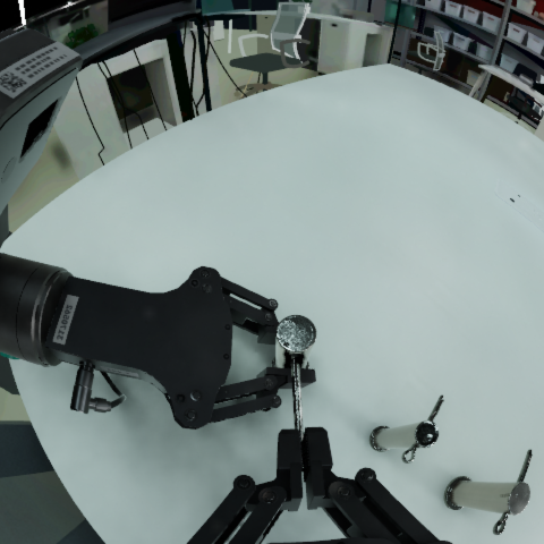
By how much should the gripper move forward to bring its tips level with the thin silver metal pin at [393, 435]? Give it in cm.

Around 0.6 cm to go.

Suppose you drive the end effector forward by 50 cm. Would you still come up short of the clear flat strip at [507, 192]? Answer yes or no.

No

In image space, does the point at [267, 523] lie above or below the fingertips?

The point at [267, 523] appears below the fingertips in the image.

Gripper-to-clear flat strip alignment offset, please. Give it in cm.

34.1 cm right and 8.1 cm up in the gripper's frame.

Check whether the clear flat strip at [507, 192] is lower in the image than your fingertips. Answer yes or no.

No.

